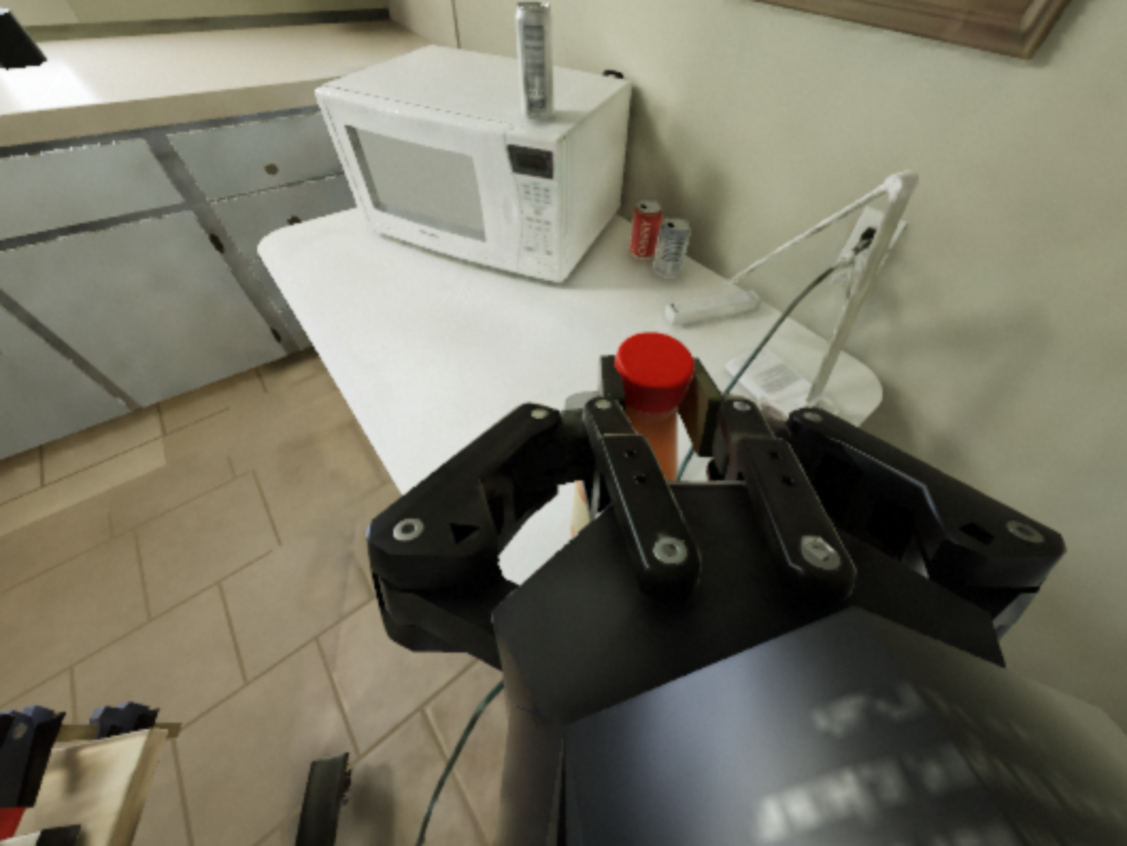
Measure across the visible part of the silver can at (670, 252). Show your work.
Physical size ≈ 13.0 cm
Edge pixels: (665, 278), (678, 217)
Size in the image = √((678 - 665)² + (278 - 217)²) = 62 px
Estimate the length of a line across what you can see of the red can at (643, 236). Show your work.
Physical size ≈ 12.5 cm
Edge pixels: (639, 256), (651, 200)
Size in the image = √((651 - 639)² + (256 - 200)²) = 57 px
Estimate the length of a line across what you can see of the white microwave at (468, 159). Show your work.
Physical size ≈ 62.2 cm
Edge pixels: (333, 140), (622, 181)
Size in the image = √((622 - 333)² + (181 - 140)²) = 292 px
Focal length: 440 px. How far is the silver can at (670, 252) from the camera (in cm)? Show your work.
Depth = focal length × physical size / size in the image = 440 × 13.0 / 62 = 92.3 cm
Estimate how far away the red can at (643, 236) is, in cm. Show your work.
Depth = focal length × physical size / size in the image = 440 × 12.5 / 57 = 96.5 cm
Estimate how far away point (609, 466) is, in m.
0.094
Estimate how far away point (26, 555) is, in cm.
119.7
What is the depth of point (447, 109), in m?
0.790
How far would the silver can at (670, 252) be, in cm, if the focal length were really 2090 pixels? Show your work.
Depth = focal length × physical size / size in the image = 2090 × 13.0 / 62 = 438.2 cm
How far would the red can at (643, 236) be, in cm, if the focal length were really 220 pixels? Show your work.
Depth = focal length × physical size / size in the image = 220 × 12.5 / 57 = 48.2 cm
